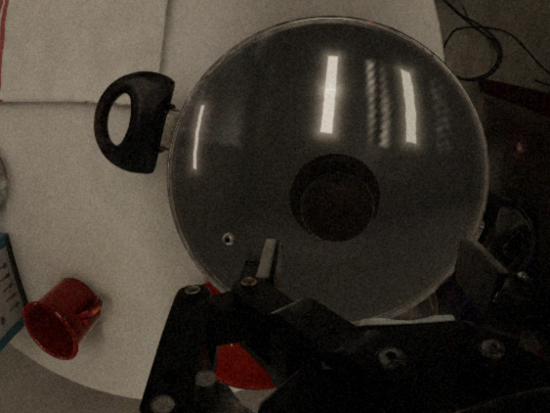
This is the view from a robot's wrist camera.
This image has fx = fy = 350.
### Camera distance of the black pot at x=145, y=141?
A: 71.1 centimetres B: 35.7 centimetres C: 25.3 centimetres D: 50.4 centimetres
C

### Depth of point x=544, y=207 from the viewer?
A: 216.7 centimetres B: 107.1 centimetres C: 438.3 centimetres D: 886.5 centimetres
B

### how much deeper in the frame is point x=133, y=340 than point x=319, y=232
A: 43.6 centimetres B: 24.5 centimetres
B

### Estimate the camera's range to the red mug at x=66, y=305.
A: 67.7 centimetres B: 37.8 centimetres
B

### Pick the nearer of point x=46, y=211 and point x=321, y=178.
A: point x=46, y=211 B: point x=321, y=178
B

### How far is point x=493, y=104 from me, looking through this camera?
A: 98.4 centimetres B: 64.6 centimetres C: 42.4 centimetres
A

